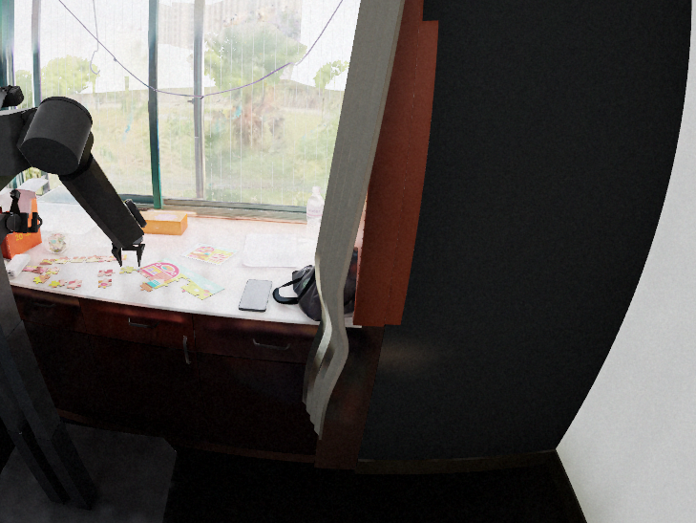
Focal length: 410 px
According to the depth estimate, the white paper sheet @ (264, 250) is 1.55 m from the camera.
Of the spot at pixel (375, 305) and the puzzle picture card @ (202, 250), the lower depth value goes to the spot at pixel (375, 305).
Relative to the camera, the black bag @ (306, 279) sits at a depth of 1.26 m.
